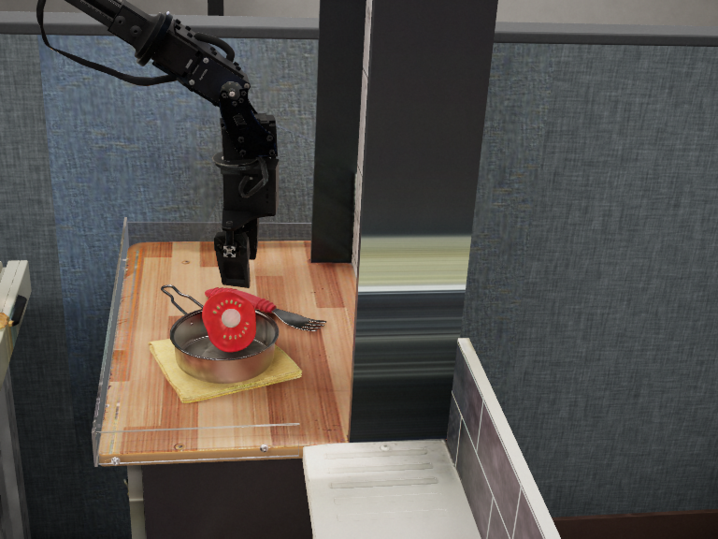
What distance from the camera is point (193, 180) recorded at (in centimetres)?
118.9

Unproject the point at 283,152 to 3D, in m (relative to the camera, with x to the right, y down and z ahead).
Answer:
(-0.091, -0.141, 1.189)

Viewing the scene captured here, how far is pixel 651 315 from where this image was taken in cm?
137.1

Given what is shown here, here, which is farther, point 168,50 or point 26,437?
point 26,437

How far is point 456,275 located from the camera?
2.500 ft

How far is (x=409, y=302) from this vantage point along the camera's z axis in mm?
767

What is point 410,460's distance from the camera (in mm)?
802

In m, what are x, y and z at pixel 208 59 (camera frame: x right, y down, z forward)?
(-0.125, -0.173, 0.811)

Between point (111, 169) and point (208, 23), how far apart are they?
209mm

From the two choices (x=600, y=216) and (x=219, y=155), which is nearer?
(x=219, y=155)

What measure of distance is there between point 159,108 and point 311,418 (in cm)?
47.3

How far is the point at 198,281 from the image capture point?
1.067 meters

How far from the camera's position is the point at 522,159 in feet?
4.056

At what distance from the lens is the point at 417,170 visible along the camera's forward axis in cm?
71.8

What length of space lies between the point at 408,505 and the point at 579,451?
2.538 ft

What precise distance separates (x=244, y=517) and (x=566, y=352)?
2.194 ft

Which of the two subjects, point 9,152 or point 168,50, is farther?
point 9,152
